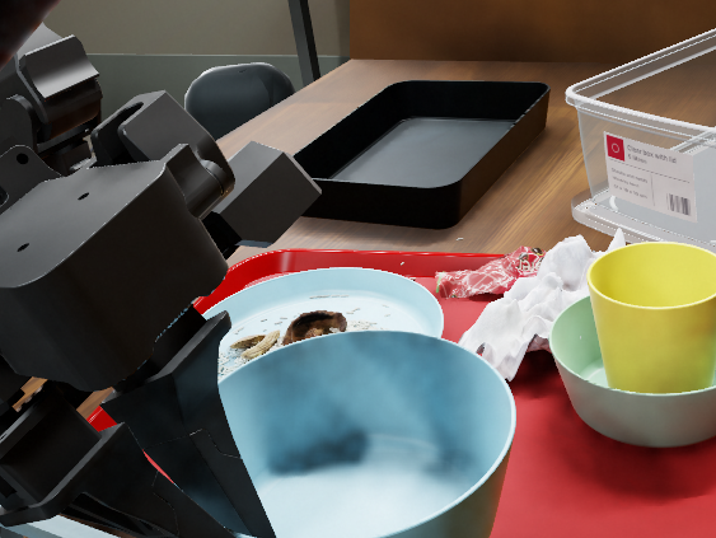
farther target (point (553,14), the yellow cup at (665,318)): point (553,14)
closest between point (130,504) and the black bin at (447,134): point (130,504)
farther one between point (600,520) and point (59,464): point (600,520)
